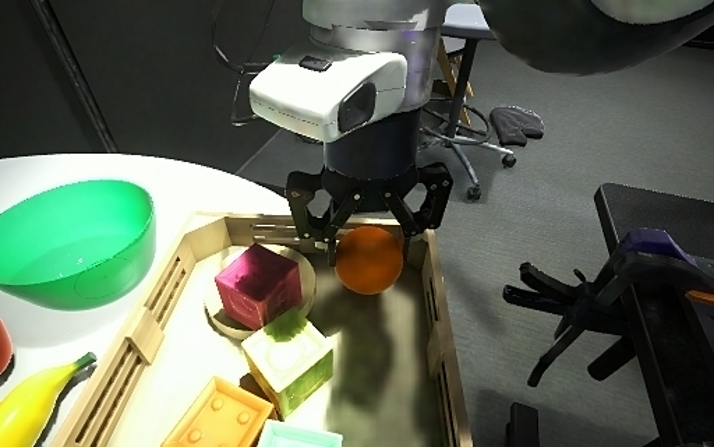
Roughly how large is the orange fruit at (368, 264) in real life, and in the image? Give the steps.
Actual span ≈ 6.6 cm
Edge pixels: (368, 226), (368, 294)
Span in pixels = 294 − 226 = 68 px
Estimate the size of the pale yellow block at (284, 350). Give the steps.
Actual span ≈ 7.3 cm
Edge pixels: (266, 324), (314, 392)
Span in pixels = √((314 − 266)² + (392 − 324)²) = 83 px
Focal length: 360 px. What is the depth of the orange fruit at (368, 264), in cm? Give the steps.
Distance = focal length × actual span / span in pixels = 360 × 6.6 / 68 = 34.9 cm
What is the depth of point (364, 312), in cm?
37.1
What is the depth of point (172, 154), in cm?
132.8
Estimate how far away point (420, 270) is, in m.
0.414
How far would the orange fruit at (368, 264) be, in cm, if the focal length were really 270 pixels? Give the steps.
Distance = focal length × actual span / span in pixels = 270 × 6.6 / 68 = 26.2 cm
